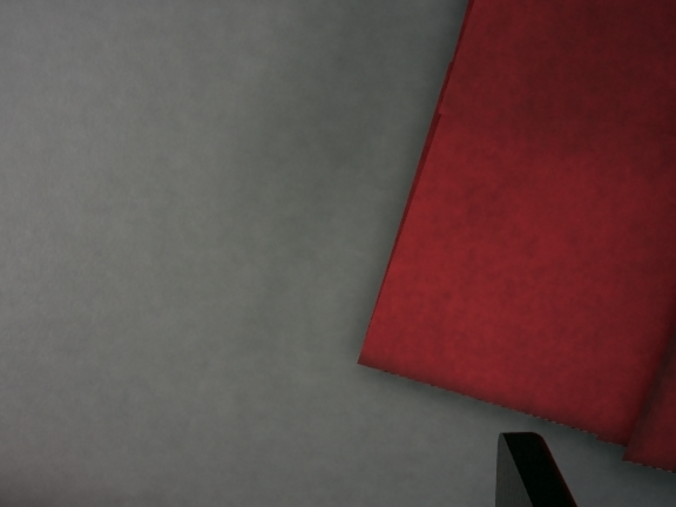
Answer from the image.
Input: Determine whether pixel x=589, y=117 is positioned farther from the camera than pixel x=123, y=488.
Output: nope
Input: Find the distance between pixel x=549, y=271 and the camera. (Unit: centimetres)
Output: 27.6 cm
Input: Find the depth of pixel x=335, y=242. (Unit: centimetres)
Output: 28.4 cm
